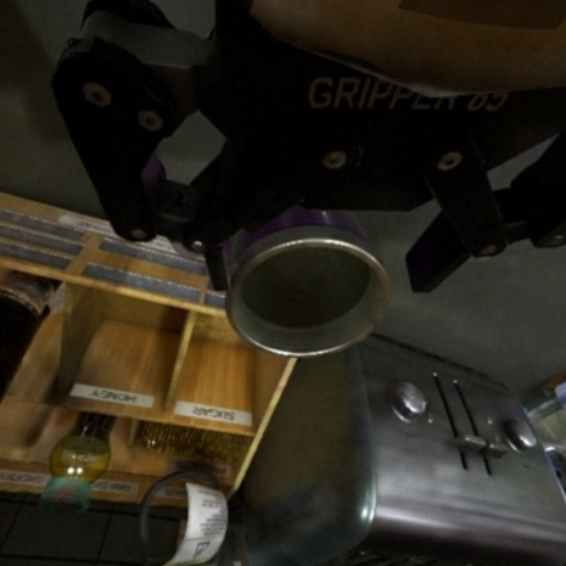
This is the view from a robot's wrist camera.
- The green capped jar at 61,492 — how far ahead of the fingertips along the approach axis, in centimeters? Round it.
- Around 17 centimeters to go.
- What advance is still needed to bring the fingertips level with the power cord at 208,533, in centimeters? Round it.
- 23 centimeters.
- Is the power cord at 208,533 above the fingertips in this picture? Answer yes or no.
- No.
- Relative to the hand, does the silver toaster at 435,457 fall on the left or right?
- The answer is right.
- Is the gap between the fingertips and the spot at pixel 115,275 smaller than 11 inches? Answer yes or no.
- yes
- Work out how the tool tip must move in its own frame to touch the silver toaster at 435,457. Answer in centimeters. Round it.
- You'd move 14 centimeters right, 9 centimeters down and 19 centimeters forward.
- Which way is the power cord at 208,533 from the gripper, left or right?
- Left, I think.
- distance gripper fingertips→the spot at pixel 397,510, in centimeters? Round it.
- That's about 23 centimeters.
